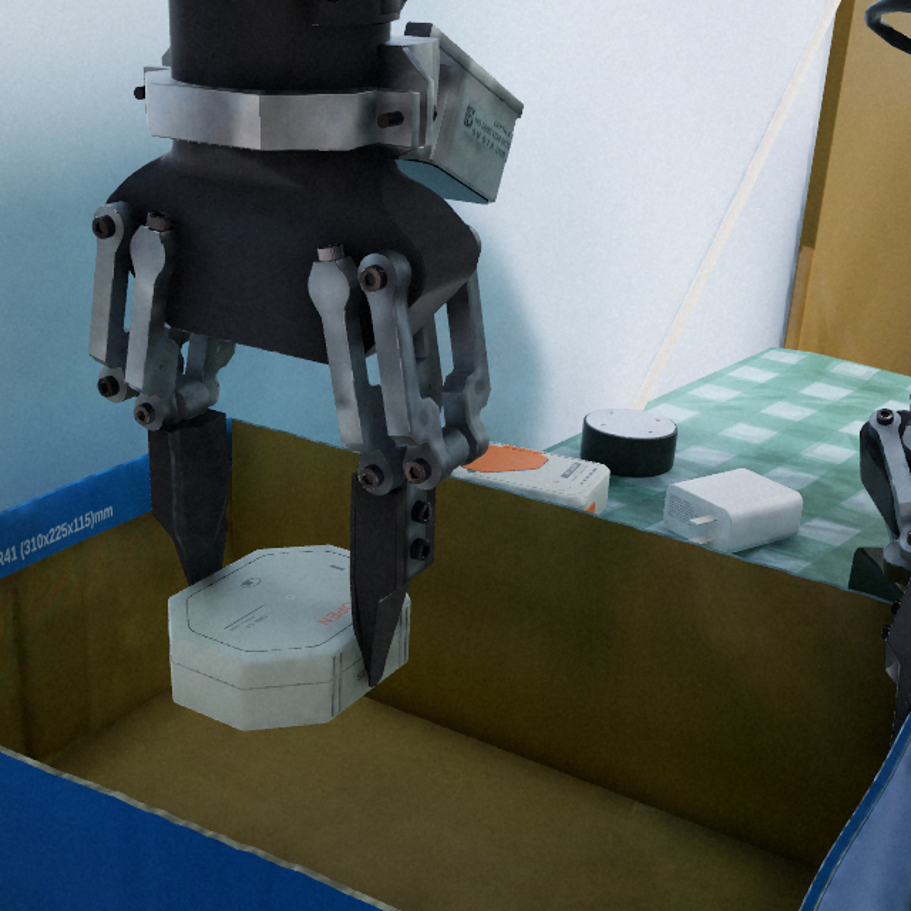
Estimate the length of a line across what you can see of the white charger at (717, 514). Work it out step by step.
Actual span ≈ 7.9 cm
Opposite edges: (666, 526), (801, 495)
Span in pixels = √((801 - 666)² + (526 - 495)²) = 139 px
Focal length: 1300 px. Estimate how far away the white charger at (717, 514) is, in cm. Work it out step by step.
Distance = focal length · actual span / span in pixels = 1300 · 7.9 / 139 = 73.9 cm
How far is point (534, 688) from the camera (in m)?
0.53
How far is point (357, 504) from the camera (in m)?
0.31
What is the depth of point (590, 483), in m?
0.77
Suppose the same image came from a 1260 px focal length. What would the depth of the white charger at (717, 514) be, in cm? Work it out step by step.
Distance = focal length · actual span / span in pixels = 1260 · 7.9 / 139 = 71.6 cm
